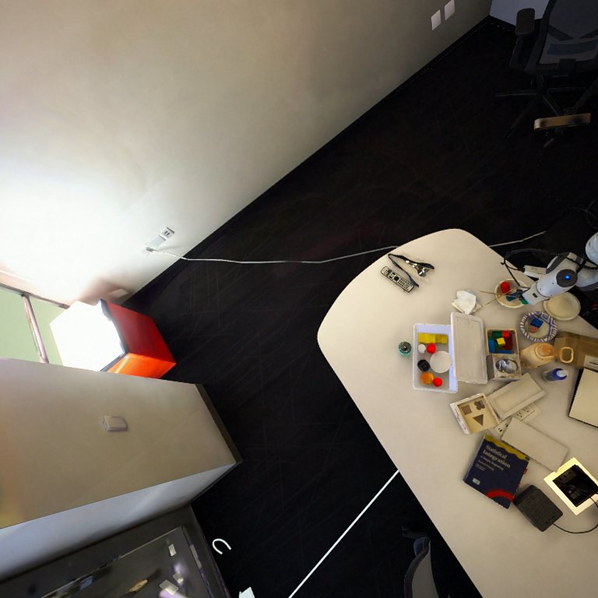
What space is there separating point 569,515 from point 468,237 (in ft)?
4.439

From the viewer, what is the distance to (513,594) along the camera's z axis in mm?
1343

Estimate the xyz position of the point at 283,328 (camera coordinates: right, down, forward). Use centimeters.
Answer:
(-13.0, 25.0, 281.9)

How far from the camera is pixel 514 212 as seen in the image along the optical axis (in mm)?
2574

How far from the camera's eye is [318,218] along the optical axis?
3071 millimetres

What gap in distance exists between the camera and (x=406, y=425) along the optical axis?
5.405 ft

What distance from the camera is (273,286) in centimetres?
297.6

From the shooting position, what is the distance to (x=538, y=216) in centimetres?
251.3

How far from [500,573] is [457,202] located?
242.0 cm

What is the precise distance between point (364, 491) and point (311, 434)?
0.518 meters

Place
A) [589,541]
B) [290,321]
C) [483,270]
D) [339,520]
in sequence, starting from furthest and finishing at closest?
[290,321]
[339,520]
[483,270]
[589,541]

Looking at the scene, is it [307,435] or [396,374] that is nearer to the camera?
[396,374]

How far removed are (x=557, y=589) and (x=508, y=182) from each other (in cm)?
258.6

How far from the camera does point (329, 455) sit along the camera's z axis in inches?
94.43

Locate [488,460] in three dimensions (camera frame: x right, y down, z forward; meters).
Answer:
(0.847, 0.722, 1.470)

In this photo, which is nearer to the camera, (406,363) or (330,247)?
(406,363)

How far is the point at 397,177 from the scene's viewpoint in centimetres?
297.2

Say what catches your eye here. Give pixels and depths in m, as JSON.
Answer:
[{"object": "office chair", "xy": [568, 43], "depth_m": 2.120}, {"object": "tan water bottle", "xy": [532, 362], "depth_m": 1.460}, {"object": "thick blue book", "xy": [494, 481], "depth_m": 1.439}, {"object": "white tub lid", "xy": [462, 335], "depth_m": 1.621}, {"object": "white rectangular slab", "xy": [538, 444], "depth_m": 1.462}]
